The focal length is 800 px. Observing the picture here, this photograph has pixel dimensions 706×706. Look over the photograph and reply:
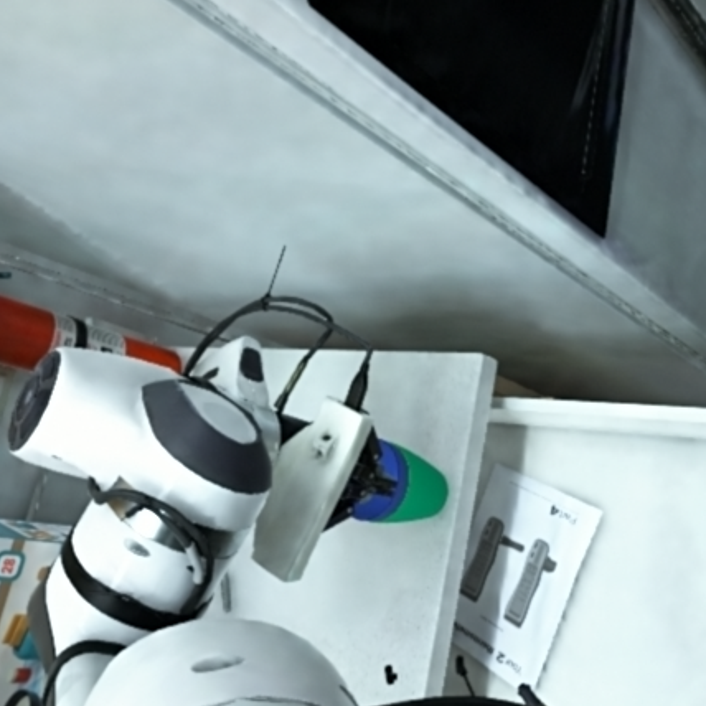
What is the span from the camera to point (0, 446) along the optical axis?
113.7 cm

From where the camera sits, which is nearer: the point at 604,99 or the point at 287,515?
the point at 287,515

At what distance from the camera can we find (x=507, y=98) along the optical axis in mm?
587

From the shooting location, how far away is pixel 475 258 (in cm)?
76.4

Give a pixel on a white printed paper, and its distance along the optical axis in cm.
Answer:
(531, 586), 89.0 cm

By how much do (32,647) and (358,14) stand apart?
82.9 centimetres

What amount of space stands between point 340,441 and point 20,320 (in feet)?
1.975

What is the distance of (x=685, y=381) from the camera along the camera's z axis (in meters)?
1.090

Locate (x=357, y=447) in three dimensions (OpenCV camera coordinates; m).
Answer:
(0.004, 0.068, 0.590)

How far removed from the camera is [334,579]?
88.7 cm

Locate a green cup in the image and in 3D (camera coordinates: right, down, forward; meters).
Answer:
[418,507], at (0.063, 0.146, 0.769)

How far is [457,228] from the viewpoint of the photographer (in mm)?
697

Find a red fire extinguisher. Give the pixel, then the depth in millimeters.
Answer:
[14, 327], 1019 millimeters

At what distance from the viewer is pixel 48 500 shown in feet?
3.825

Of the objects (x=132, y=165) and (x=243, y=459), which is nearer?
(x=243, y=459)

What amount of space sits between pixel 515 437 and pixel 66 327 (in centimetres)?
58.8

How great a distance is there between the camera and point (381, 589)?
839mm

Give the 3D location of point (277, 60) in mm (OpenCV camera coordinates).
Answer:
(-46, -184, 504)

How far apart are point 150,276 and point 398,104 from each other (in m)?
0.663
